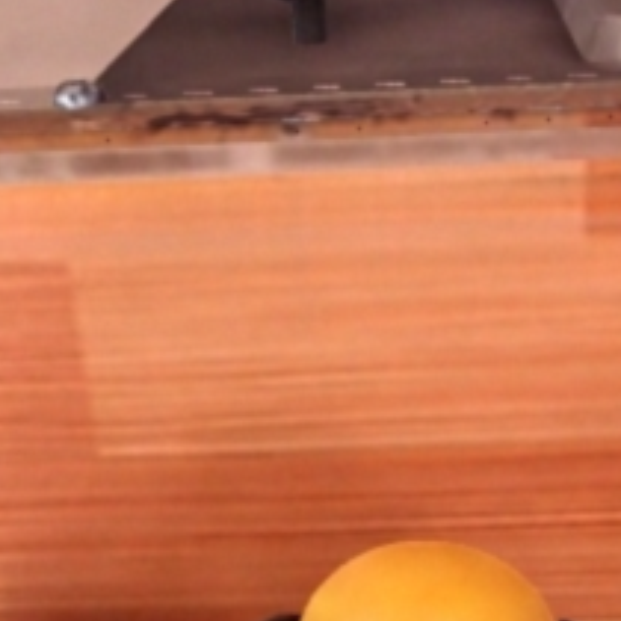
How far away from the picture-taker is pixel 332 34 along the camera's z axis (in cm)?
33.8

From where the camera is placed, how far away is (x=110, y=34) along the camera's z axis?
45.9 centimetres

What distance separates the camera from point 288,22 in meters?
0.36

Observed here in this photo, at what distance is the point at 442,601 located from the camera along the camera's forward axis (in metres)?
0.13
